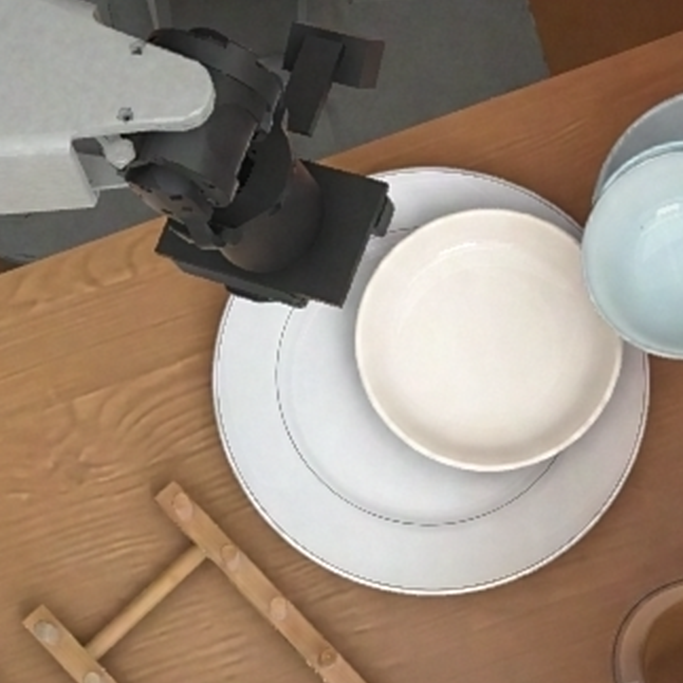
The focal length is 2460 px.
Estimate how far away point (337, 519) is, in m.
1.41
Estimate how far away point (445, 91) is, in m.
2.06
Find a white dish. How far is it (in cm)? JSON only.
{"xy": [476, 294], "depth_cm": 142.2}
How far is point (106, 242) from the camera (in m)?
1.46
